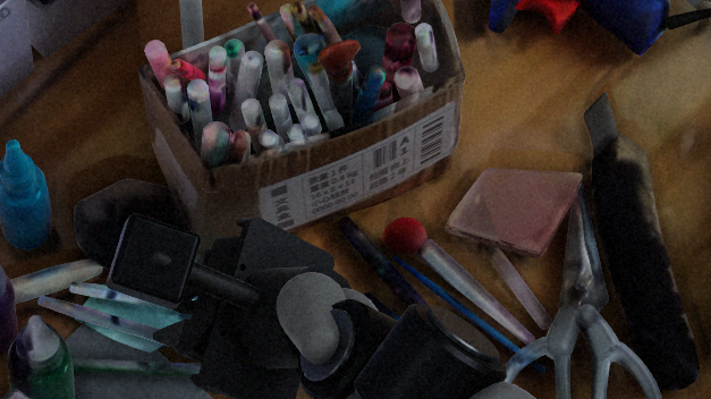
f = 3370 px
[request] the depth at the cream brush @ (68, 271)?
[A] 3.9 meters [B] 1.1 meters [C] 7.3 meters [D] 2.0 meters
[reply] [D]
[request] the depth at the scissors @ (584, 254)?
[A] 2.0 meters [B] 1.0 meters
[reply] [A]
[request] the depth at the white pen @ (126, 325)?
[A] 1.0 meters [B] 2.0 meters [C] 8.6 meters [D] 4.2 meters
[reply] [B]
